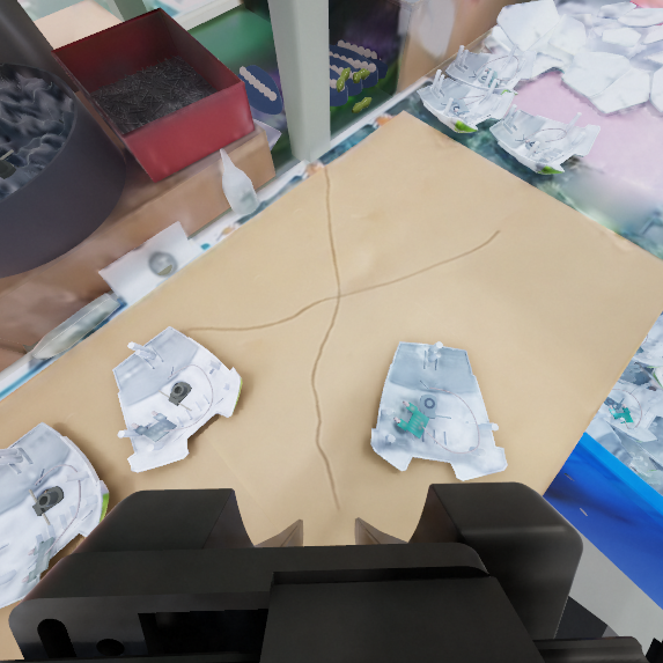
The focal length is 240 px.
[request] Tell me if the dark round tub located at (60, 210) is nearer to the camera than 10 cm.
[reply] no
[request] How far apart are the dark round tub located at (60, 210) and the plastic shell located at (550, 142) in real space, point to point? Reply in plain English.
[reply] About 55.6 cm, straight-line.
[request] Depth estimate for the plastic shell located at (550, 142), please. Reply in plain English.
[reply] 33.9 cm, roughly.
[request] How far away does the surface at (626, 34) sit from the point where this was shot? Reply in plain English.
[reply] The surface at (626, 34) sits about 39.4 cm away.
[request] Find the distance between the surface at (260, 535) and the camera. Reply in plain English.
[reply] It's about 18.7 cm away.
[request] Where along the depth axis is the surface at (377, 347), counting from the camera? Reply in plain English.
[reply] Roughly 24.2 cm from the viewpoint.
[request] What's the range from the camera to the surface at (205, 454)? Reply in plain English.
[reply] Roughly 20.9 cm.
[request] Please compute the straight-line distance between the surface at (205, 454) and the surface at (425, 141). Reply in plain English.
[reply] Close to 45.8 cm.
